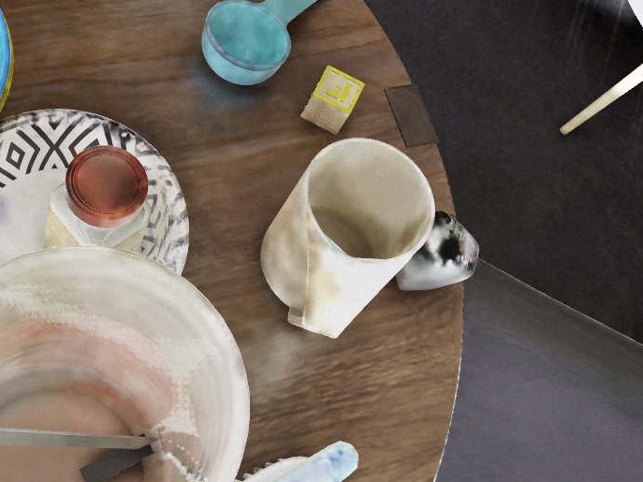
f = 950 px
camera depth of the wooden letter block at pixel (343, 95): 65 centimeters.
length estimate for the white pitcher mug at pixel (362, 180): 12 centimeters.
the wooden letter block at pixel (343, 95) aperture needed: 3 centimeters.
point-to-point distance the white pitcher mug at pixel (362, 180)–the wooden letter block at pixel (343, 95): 9 centimeters.
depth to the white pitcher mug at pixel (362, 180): 59 centimeters.
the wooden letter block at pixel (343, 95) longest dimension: 4 centimeters.
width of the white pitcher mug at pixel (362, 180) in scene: 8 centimeters.
